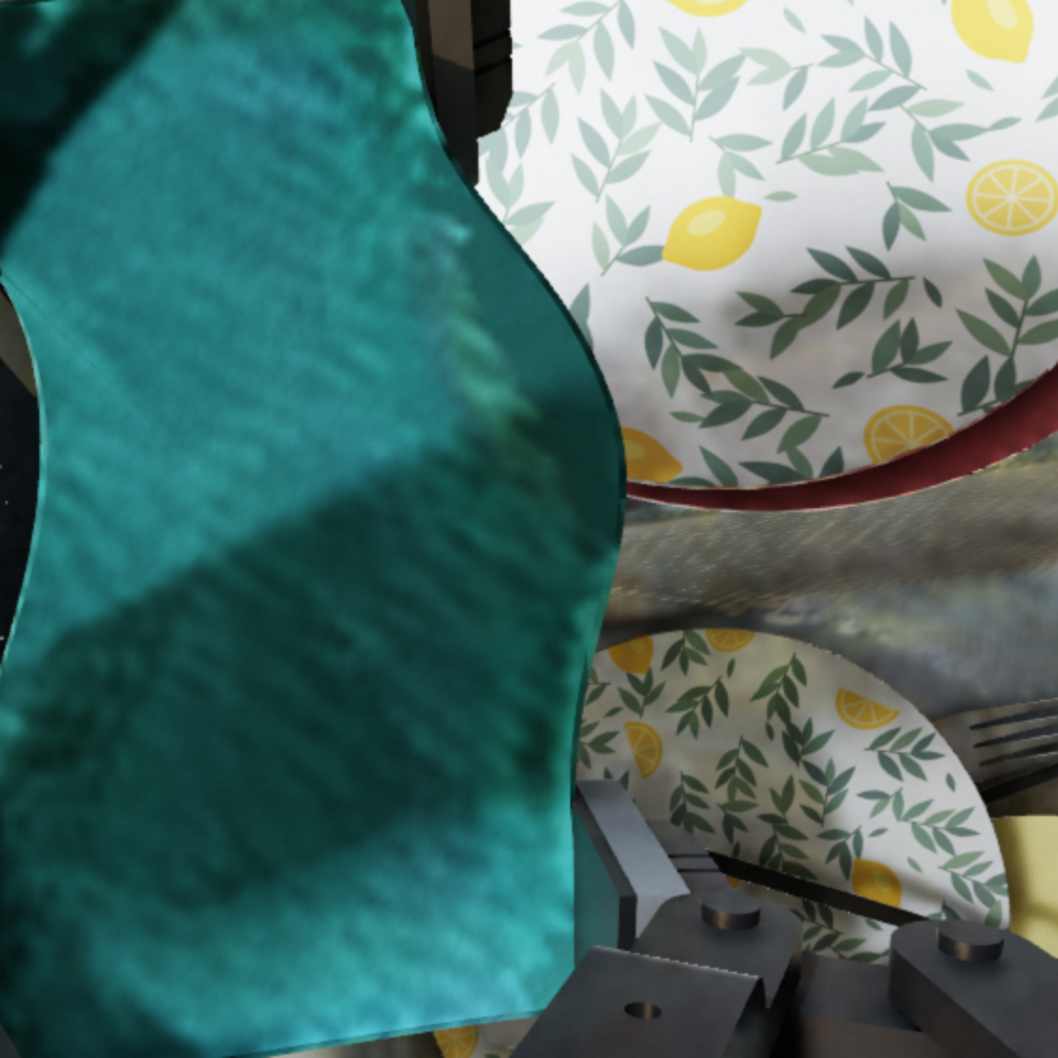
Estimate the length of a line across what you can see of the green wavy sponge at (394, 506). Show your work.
True size ≈ 6.5 cm
Endpoints: (32, 536), (626, 488)
Size in the image = √((626 − 32)² + (536 − 488)²) = 596 px
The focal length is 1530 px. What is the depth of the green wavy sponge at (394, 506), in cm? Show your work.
Distance = focal length × true size ÷ size in the image = 1530 × 6.5 ÷ 596 = 16.7 cm
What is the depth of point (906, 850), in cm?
52.7
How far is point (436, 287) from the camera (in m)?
0.170
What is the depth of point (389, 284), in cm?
17.0
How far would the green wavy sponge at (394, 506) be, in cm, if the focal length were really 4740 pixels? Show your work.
Distance = focal length × true size ÷ size in the image = 4740 × 6.5 ÷ 596 = 51.7 cm
